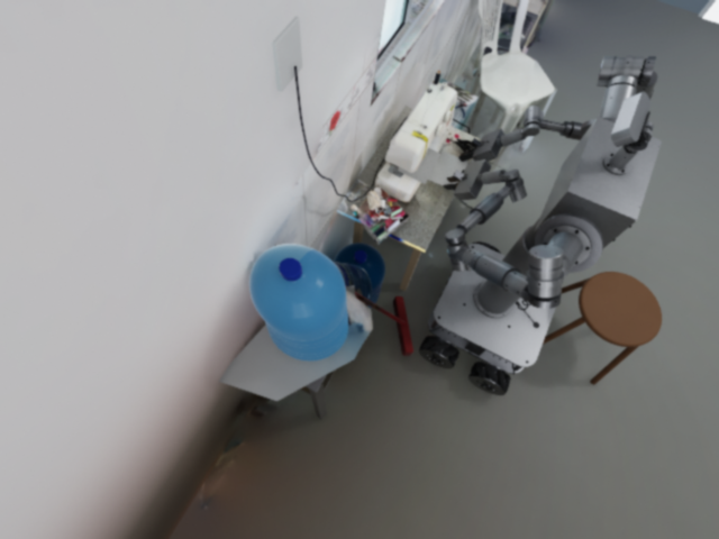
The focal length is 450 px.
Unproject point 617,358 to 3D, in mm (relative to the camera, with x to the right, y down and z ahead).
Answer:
(1147, 399, 2069)

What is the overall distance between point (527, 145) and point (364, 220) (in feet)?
5.353

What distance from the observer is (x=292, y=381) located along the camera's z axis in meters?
1.467

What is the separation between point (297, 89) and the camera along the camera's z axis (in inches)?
35.49

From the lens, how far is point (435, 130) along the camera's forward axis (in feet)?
5.367

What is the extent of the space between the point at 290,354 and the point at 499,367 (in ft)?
3.770

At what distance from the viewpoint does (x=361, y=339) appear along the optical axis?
154.4cm

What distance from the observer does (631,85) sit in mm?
1428

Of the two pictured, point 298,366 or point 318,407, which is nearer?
point 298,366

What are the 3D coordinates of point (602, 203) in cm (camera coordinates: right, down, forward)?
(62.2, -16.8, 118.7)

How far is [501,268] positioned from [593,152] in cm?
40.7

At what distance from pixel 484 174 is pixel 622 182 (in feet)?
1.661

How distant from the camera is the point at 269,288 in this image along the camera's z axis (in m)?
1.107

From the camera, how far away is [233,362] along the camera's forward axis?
4.869 feet

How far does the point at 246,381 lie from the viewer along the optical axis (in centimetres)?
146.1

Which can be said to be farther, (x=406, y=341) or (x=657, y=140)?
(x=406, y=341)

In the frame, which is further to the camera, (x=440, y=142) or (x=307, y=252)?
(x=440, y=142)
